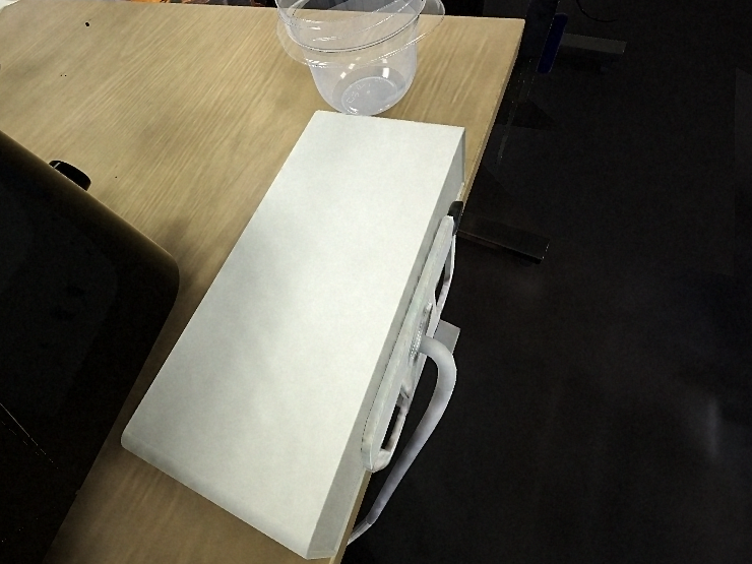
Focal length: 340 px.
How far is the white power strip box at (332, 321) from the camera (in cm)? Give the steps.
Actual size ≈ 16.2 cm
Edges: (221, 507), (450, 126)
Size in the image = √((450 - 221)² + (507 - 126)²) = 445 px
Distance = focal length · actual size / size in the image = 340 · 16.2 / 445 = 12.4 cm
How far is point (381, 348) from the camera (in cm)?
11.1
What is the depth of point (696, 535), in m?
0.663
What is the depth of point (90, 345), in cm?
14.5
